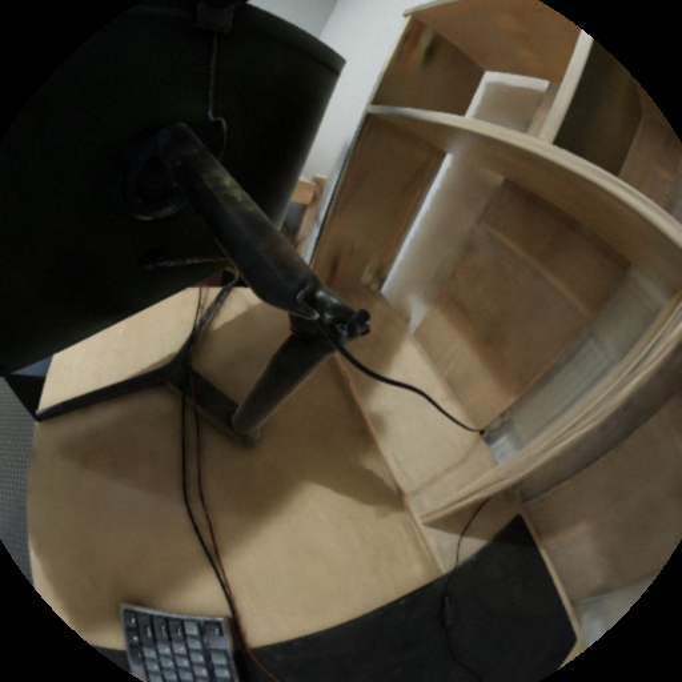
Does pixel <51, 321> appear closer to the camera than pixel <560, 291> in this picture? True or false?
true
Who is nearer to the camera, pixel <257, 225> or pixel <536, 480>?
The nearer one is pixel <257, 225>.
i need the depth for pixel <452, 588>
[centimeters] A rough figure will do.
Estimated at 26 centimetres.
So is pixel <544, 501> further from the camera than 20 centimetres, would you say? True or false?
true
What's the z-distance of pixel <348, 452> from the camera? [centimeters] A rough figure will do.
The depth is 42 centimetres.
Work out how far pixel <544, 501> is from pixel <452, 588>. [centimeters] A rough figure will do.
Best guess: 26 centimetres.
